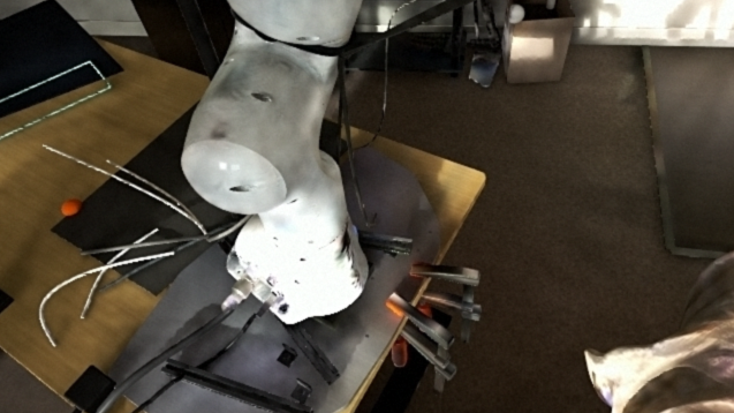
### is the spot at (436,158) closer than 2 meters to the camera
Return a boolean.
True

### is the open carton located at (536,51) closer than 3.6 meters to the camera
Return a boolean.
True

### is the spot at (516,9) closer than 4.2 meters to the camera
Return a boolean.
True

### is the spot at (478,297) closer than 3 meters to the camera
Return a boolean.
True

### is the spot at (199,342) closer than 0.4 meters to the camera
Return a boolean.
False

